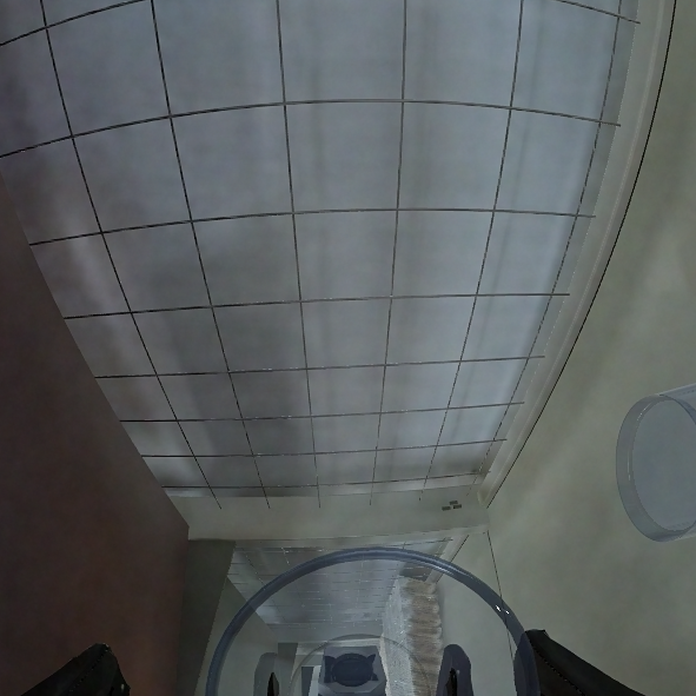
Q: How far laterally do the gripper fingers have to travel to be aligned with pixel [543, 93]?
A: Right: 14.9 centimeters
Q: How much left-right adjustment before the fingers are lined up with pixel [389, 91]?
A: Right: 4.7 centimeters
Q: quick check: pixel [636, 664] left or right of the tool tip
A: Right
